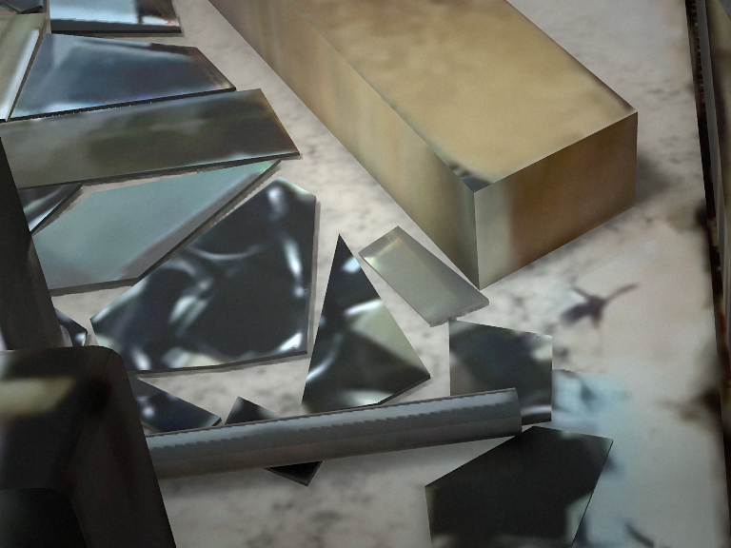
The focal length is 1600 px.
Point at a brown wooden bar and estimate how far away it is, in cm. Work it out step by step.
Location: (419, 108)
Edges: (358, 161), (520, 11)
Apparent size = sqrt((520 - 358)**2 + (161 - 11)**2) = 221 px
Actual size ~ 4.9 cm
Distance from the camera = focal length * actual size / apparent size = 1600 * 4.9 / 221 = 35.5 cm
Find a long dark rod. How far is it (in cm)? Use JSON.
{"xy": [418, 426], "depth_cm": 29.7}
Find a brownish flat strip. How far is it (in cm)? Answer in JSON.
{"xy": [227, 133], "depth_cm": 38.0}
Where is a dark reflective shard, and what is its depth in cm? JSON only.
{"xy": [261, 246], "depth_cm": 34.9}
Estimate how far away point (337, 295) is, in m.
0.336
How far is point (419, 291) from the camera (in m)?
0.334
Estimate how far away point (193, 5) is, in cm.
42.4
